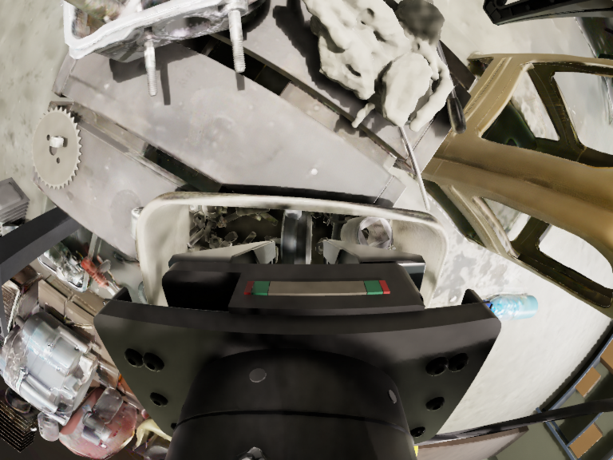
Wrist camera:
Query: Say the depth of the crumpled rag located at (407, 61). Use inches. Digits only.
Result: 4.5
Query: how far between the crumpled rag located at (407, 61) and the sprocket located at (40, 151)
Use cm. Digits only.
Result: 28.4
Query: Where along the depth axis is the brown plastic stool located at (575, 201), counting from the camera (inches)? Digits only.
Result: 7.3
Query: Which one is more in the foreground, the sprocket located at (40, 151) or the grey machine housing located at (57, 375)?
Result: sprocket
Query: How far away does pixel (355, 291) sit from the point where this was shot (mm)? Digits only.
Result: 58
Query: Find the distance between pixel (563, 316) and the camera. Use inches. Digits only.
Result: 35.3
